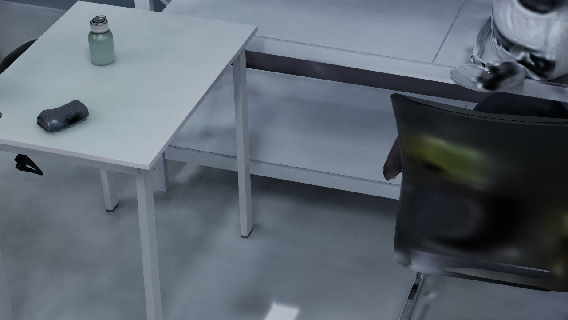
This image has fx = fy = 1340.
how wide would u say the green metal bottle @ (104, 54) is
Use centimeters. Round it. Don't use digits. Seven centimetres
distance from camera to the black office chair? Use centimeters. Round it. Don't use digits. Three hundred forty-eight centimetres
